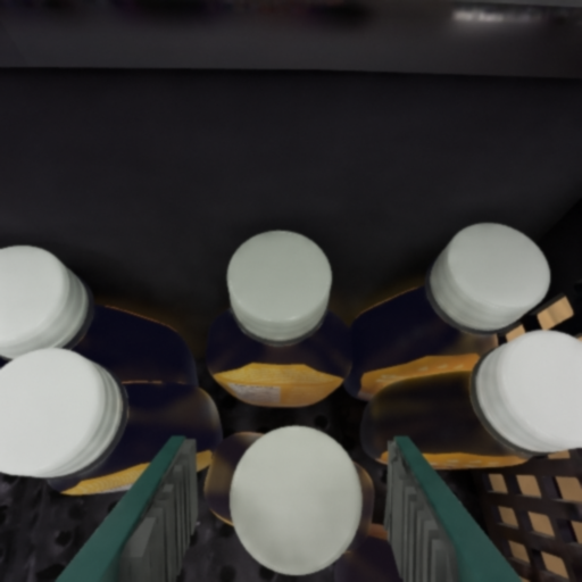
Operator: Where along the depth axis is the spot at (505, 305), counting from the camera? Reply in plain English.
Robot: Somewhere near 0.135 metres.
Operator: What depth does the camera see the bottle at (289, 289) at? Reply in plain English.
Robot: Depth: 0.136 metres.
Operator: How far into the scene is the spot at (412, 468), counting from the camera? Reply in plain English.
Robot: Close to 0.098 metres.
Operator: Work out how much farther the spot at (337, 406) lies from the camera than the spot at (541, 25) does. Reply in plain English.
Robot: Something like 0.202 metres.
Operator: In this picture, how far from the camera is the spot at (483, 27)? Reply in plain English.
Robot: 0.082 metres.
